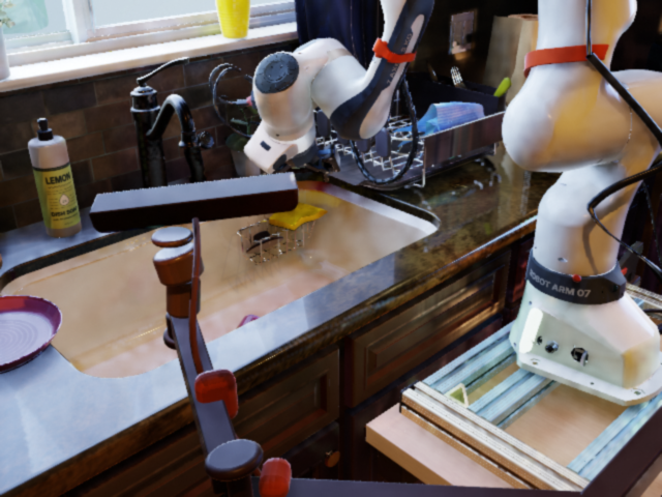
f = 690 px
> In this photo, does the dish soap bottle at <44, 156> lie less than 260 cm from the point the shot was taken from? Return JSON.
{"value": true}
> What's the range from the camera to point <348, 121>, in cm? Return JSON.
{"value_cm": 106}
> Point <654, 47> is further than the water faucet spout at <181, 104> by how much, in cm? Return JSON.
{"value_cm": 90}
> How far away from the viewer does point <362, 319> sit, in cm? Return JSON.
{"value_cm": 104}
> please estimate depth for point <388, 98>
In cm, please. Return JSON.
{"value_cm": 106}
> I'd like to know the distance between the dish soap bottle at <44, 156> and point <348, 121>. In cm, please. Return JSON.
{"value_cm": 53}
> Let me know whether point <243, 425> is farther from the camera than 200 cm. Return JSON.
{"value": false}
> For this image, determine the depth of point <21, 475>. In cm, please. Return JSON.
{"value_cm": 74}
